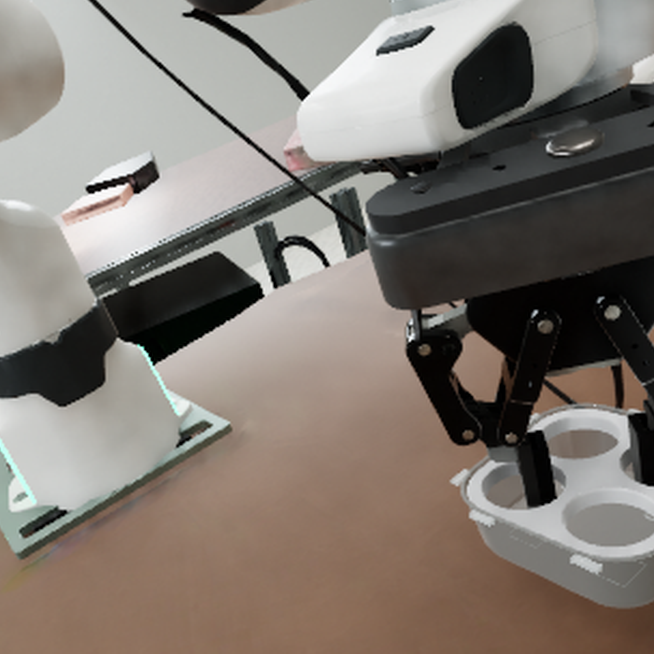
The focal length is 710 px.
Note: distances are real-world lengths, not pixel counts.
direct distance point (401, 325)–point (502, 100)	50.7 centimetres
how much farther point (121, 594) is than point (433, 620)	8.5 centimetres
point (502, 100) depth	22.3 centimetres
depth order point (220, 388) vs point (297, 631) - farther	point (220, 388)
